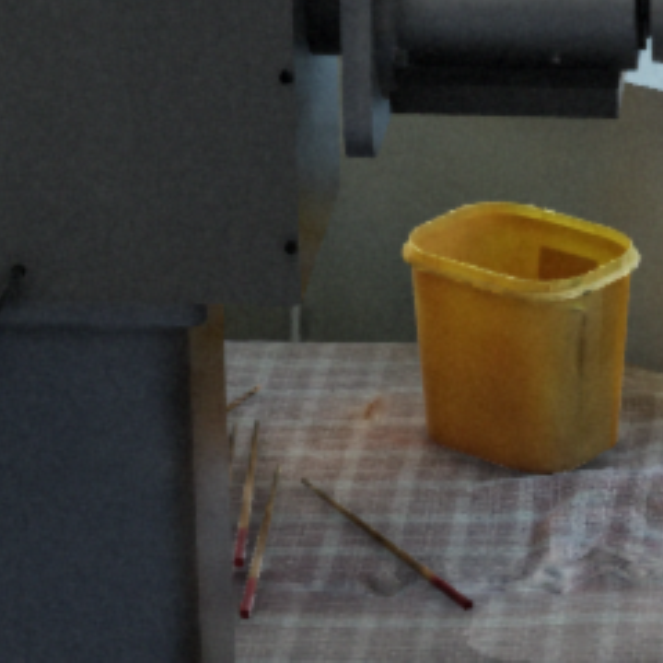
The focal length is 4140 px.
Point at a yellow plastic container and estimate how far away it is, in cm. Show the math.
Position in the image: (479, 272)
Endpoints: (497, 463), (526, 204)
Size in the image = sqrt((526 - 497)^2 + (463 - 204)^2) = 261 px
Real size: about 18.6 cm
Distance from the camera = focal length * real size / size in the image = 4140 * 18.6 / 261 = 295.0 cm
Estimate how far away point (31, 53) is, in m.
2.113
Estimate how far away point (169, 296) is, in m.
2.158
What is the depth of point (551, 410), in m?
2.780
